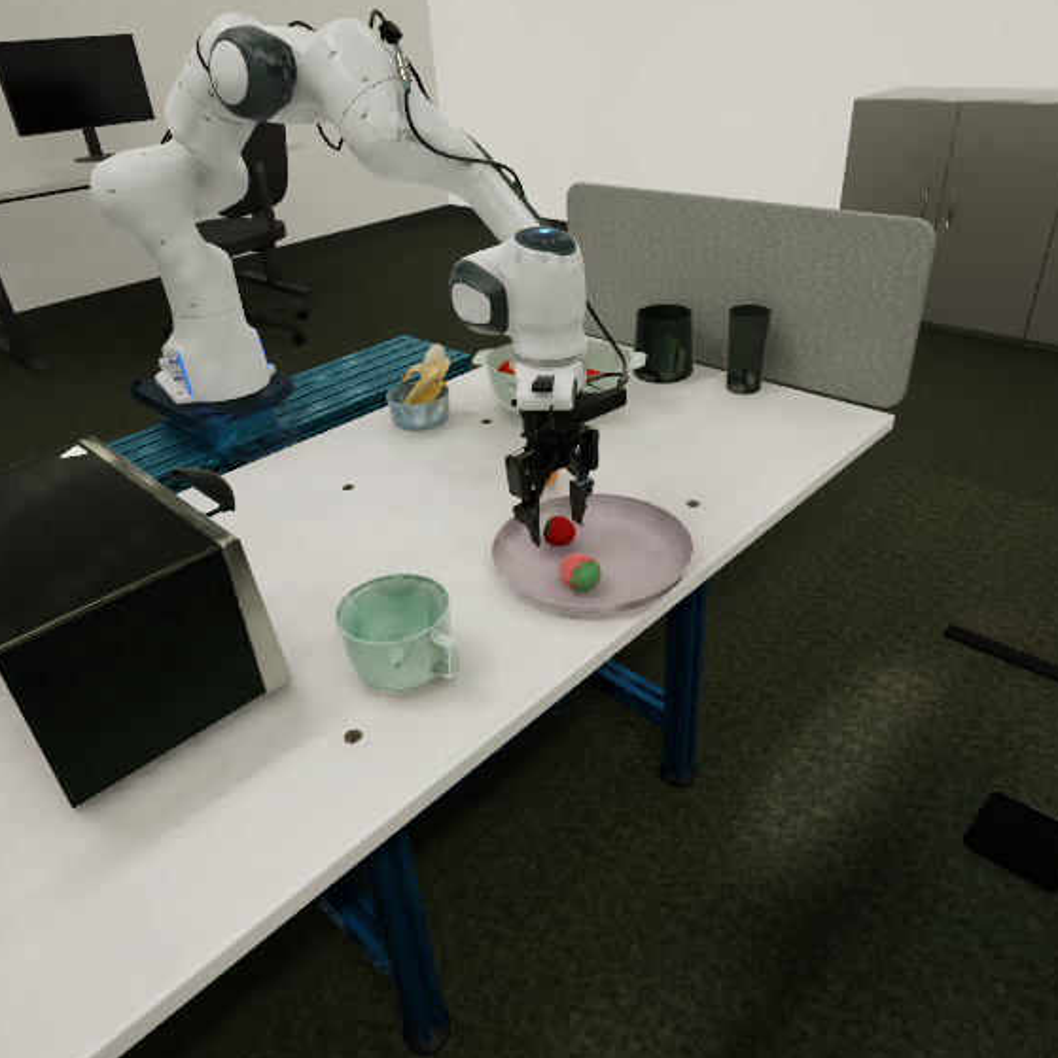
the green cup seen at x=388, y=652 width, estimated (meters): 0.12
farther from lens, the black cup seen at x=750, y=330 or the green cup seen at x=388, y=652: black cup
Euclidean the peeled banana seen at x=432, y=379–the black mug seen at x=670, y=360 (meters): 0.46
